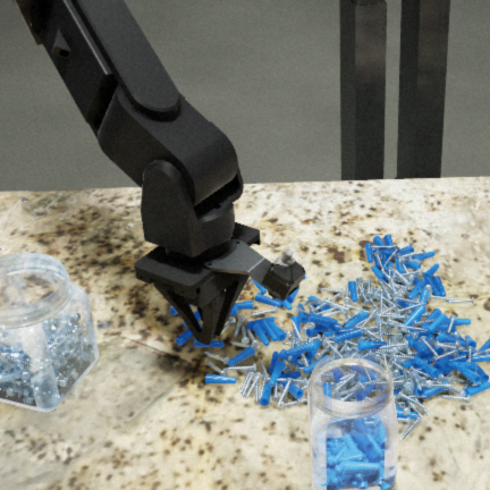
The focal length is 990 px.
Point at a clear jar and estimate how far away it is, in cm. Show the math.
Pixel: (55, 343)
Endpoints: (11, 255), (40, 411)
Size in pixels = √((40 − 11)² + (411 − 255)²) = 159 px
True size ≈ 14.4 cm
Distance from the camera = focal length × true size ÷ size in pixels = 990 × 14.4 ÷ 159 = 89.7 cm
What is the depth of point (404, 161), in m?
1.559
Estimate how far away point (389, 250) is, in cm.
110.1
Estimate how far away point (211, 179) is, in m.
0.812
